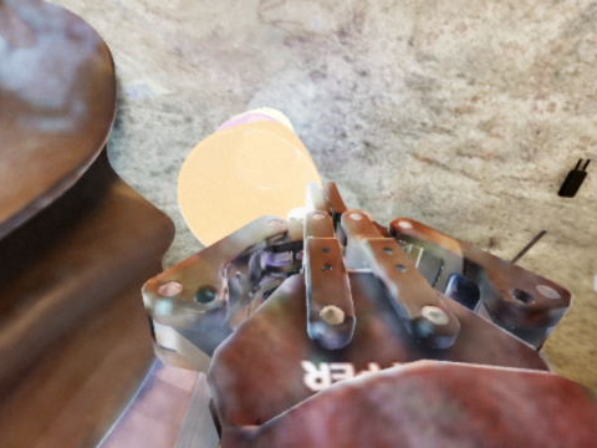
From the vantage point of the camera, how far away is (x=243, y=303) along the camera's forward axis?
115 millimetres

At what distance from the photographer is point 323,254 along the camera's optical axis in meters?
0.099

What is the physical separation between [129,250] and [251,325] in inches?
13.36

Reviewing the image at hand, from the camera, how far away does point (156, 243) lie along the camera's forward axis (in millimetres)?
399

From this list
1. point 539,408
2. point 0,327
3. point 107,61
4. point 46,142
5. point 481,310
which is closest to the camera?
point 539,408

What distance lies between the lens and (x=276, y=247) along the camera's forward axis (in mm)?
121

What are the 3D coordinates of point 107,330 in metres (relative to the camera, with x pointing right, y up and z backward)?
(-0.215, -0.119, -0.344)

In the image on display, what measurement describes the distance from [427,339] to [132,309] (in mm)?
390

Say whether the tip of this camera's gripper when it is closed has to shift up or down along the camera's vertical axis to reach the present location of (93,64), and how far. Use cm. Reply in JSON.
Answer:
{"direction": "up", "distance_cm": 14.9}

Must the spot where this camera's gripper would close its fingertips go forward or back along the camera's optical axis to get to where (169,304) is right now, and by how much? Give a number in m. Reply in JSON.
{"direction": "back", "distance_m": 0.094}

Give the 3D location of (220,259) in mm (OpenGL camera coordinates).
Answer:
(-25, -11, -100)

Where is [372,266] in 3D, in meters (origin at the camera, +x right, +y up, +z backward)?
(0.023, -0.014, -0.101)

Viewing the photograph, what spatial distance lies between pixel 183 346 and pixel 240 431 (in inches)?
1.45

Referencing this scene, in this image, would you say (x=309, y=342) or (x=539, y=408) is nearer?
(x=539, y=408)

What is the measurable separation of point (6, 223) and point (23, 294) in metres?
0.073

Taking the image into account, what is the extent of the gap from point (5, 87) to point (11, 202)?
0.568 ft

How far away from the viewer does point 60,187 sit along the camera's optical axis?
0.277 m

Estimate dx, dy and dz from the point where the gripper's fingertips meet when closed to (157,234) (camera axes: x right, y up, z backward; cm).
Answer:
(-19.1, -2.7, -21.9)

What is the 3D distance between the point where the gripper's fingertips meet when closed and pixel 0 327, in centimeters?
27.9

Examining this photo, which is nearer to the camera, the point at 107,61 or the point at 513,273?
the point at 513,273

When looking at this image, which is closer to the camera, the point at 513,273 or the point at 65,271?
the point at 513,273

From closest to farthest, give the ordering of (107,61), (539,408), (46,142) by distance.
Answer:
1. (539,408)
2. (46,142)
3. (107,61)

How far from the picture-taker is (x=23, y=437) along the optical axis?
247 mm

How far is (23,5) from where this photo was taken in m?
0.292

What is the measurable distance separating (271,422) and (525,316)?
0.081m

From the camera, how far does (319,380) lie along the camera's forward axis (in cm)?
6.9

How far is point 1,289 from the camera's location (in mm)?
263
